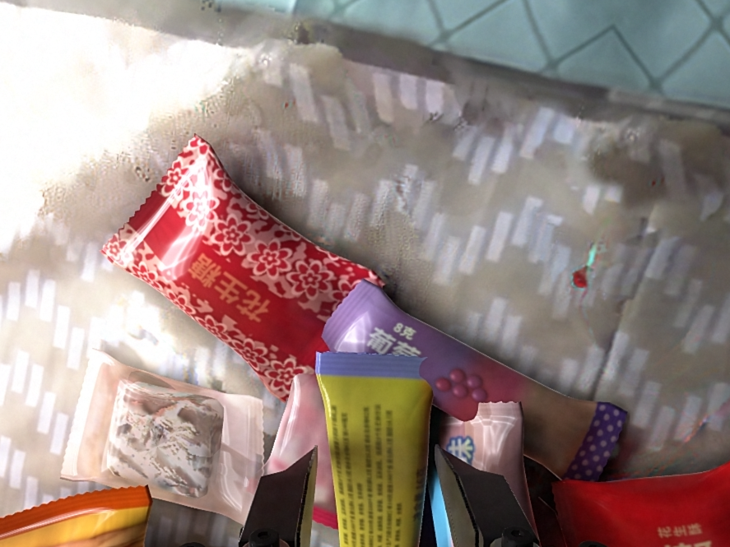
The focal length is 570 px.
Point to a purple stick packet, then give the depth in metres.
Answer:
(382,328), 0.176 metres

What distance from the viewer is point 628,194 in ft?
0.570

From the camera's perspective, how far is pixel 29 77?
0.191m

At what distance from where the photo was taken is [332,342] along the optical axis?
184mm

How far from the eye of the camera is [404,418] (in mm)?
173

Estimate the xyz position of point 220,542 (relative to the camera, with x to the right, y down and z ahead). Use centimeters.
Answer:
(-5.3, 9.8, 20.8)

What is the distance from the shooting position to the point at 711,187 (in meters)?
0.171

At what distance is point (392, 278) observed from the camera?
18.5 cm

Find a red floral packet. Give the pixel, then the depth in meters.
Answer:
(301,285), 0.175 meters

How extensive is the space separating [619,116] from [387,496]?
135 mm

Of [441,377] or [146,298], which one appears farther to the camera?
[146,298]

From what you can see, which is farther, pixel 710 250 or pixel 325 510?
pixel 325 510

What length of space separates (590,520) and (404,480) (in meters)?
0.059

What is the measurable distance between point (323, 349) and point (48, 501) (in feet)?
0.407

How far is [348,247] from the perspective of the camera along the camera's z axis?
18.5cm

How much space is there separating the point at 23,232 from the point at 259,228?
0.090m

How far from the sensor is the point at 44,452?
0.210 m

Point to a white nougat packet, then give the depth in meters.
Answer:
(147, 435), 0.189 meters

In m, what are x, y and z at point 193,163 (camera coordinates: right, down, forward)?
(-0.053, -0.034, 0.176)

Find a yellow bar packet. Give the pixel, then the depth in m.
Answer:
[374, 499], 0.177 m
